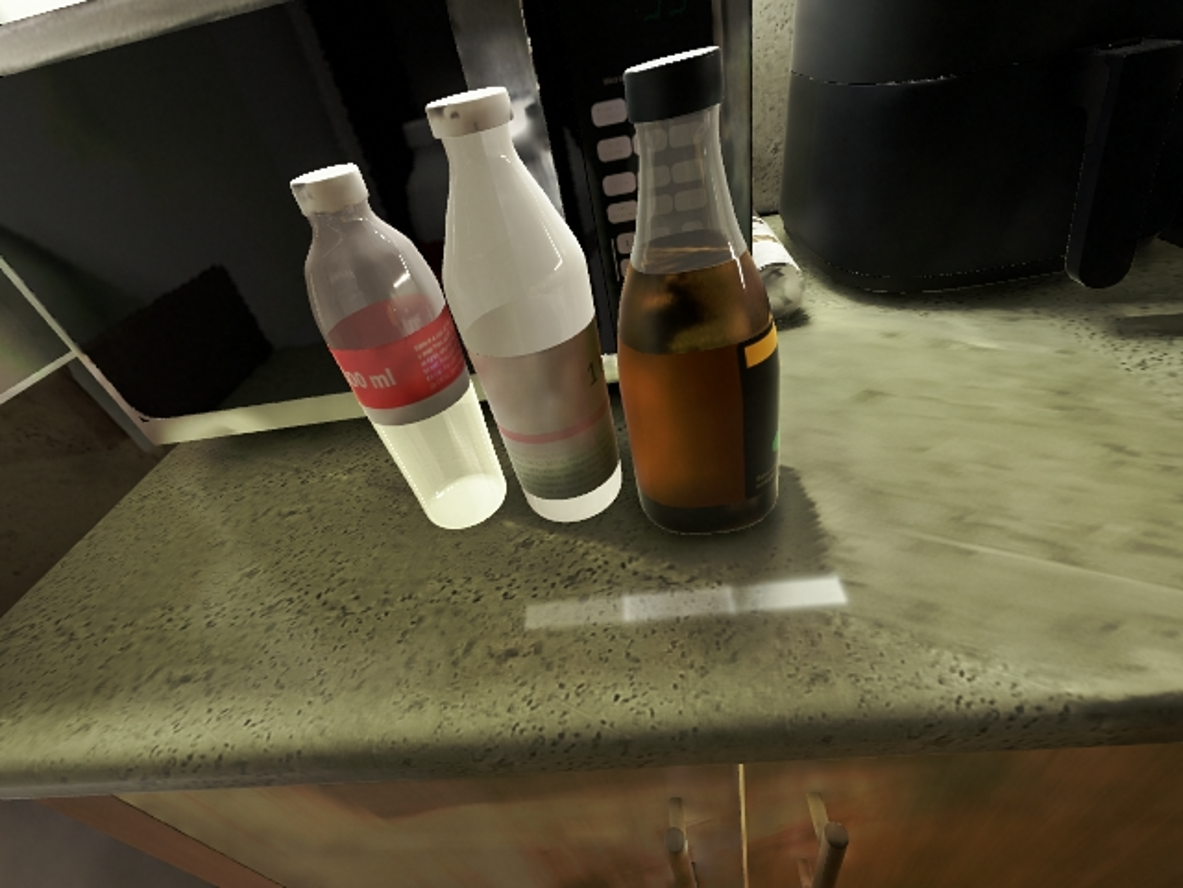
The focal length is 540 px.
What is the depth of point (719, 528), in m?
0.283
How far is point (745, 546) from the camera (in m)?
0.280
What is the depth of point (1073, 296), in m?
0.403
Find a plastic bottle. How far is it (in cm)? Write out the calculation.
Location: (557, 376)
Endpoints: (478, 133), (577, 521)
Size in pixels = √((577 − 478)² + (521 − 133)²) = 400 px
Real size ≈ 19.3 cm
Distance from the camera = focal length × real size / size in pixels = 540 × 19.3 / 400 = 26.1 cm
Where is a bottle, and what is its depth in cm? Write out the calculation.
Location: (712, 339)
Endpoints: (617, 335), (770, 310)
Size in pixels = √((770 − 617)² + (335 − 310)²) = 155 px
Real size ≈ 6.6 cm
Distance from the camera = focal length × real size / size in pixels = 540 × 6.6 / 155 = 23.0 cm
